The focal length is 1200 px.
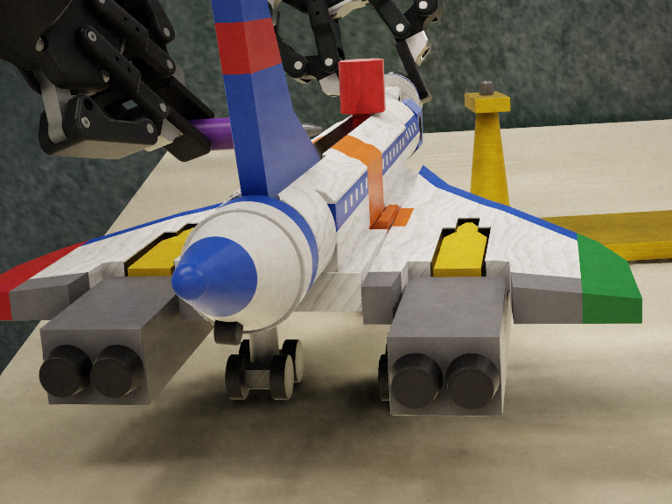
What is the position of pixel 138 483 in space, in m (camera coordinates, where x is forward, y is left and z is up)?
(0.403, 0.066, -0.078)

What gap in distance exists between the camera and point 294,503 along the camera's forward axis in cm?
38.1

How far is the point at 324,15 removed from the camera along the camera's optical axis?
72.8cm

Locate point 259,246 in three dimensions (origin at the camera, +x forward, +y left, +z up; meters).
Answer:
(0.309, 0.020, 0.001)

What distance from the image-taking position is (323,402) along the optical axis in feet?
1.55

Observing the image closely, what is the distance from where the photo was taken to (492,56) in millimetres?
1336

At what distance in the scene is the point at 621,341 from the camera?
20.95 inches

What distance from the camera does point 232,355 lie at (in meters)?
0.48

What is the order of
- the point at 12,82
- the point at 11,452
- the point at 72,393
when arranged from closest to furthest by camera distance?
the point at 72,393
the point at 11,452
the point at 12,82

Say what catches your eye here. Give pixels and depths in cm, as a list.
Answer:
- tail cone (231,261): 29.2 cm
- landing gear (259,365): 48.1 cm
- wing (582,280): 38.1 cm
- engine (430,366): 34.5 cm

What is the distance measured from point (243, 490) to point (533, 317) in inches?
4.35

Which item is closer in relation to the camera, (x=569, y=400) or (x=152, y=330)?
(x=152, y=330)

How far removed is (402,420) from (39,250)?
988 mm

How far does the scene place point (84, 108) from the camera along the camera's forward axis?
566 millimetres

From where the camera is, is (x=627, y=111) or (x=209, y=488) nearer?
(x=209, y=488)

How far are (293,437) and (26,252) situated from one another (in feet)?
3.25

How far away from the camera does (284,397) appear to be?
1.550 feet

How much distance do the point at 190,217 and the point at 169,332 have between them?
108 mm
